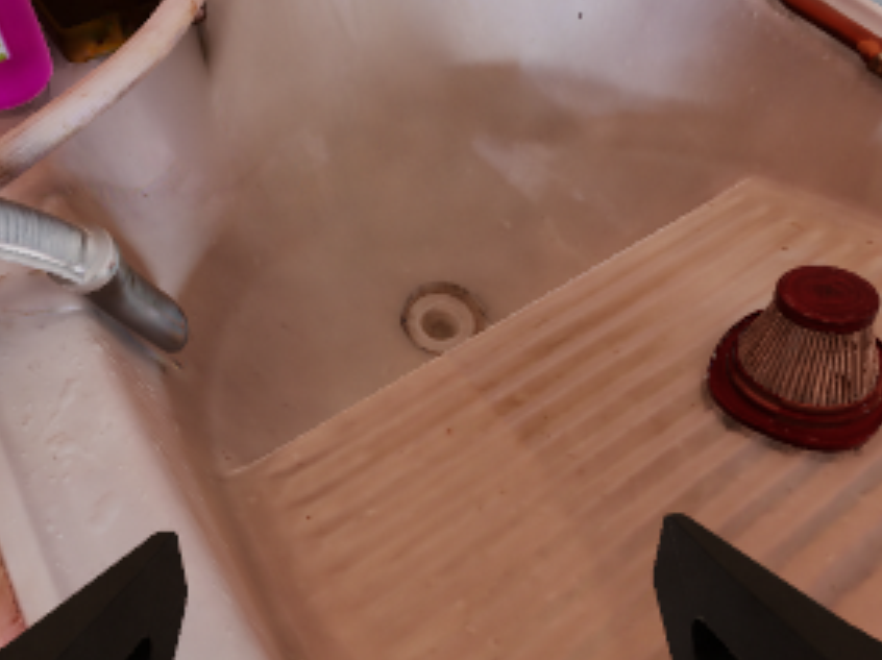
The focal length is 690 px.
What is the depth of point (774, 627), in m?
0.075
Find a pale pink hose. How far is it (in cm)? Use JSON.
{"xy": [79, 107], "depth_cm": 34.1}
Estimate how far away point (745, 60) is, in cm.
54.9
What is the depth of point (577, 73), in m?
0.637
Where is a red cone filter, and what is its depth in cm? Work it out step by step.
Position in the image: (789, 348)
Edges: (754, 431), (881, 303)
Span in the image = sqrt((881 - 754)**2 + (431 - 303)**2) = 180 px
Physical span ~ 8.8 cm
Depth = focal length * physical span / span in the image = 690 * 8.8 / 180 = 33.7 cm
